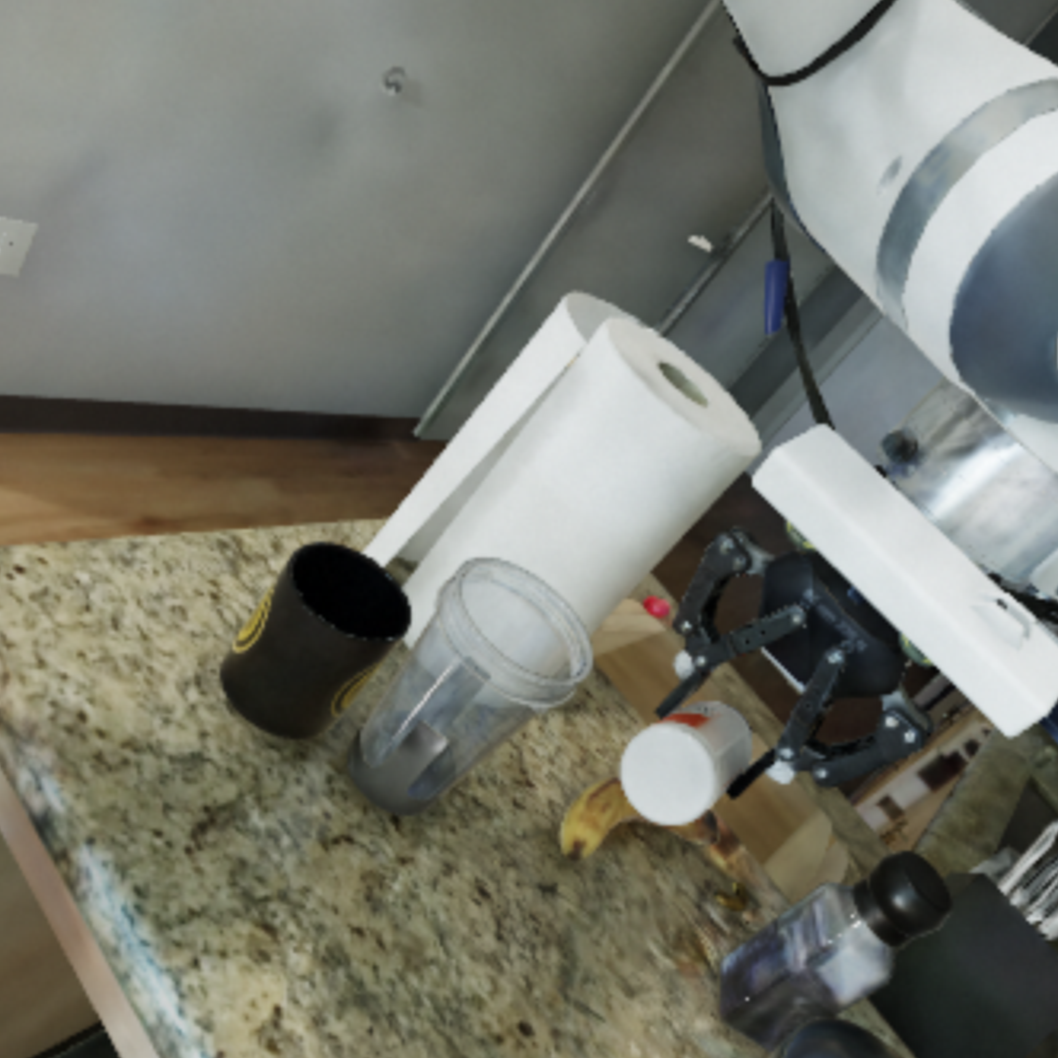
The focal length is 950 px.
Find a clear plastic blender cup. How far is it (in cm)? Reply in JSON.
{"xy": [460, 680], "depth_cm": 53.8}
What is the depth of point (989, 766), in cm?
169.6
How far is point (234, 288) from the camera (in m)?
2.110
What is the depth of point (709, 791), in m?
0.458
